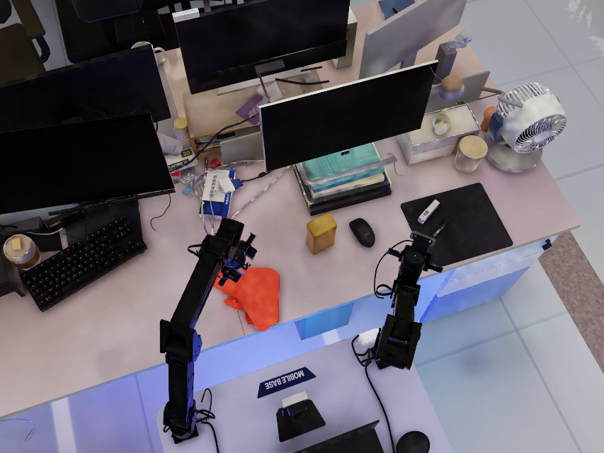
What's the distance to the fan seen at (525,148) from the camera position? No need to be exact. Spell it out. one hundred ninety-four centimetres
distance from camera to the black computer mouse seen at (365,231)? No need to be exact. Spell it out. one hundred ninety centimetres
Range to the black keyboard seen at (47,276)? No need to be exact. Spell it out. one hundred eighty centimetres
